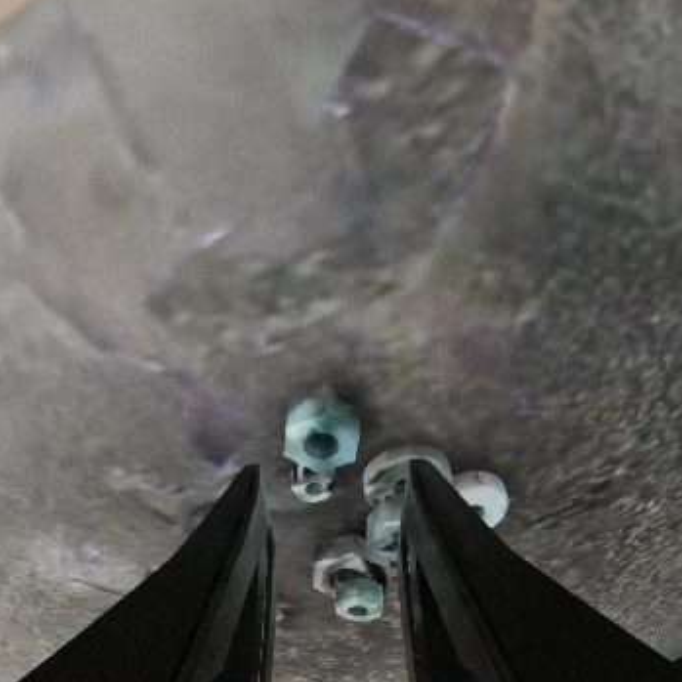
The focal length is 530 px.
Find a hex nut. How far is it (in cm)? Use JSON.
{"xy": [331, 426], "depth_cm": 11.0}
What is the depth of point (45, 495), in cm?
13.9
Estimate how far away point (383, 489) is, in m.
0.128
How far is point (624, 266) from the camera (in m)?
0.105
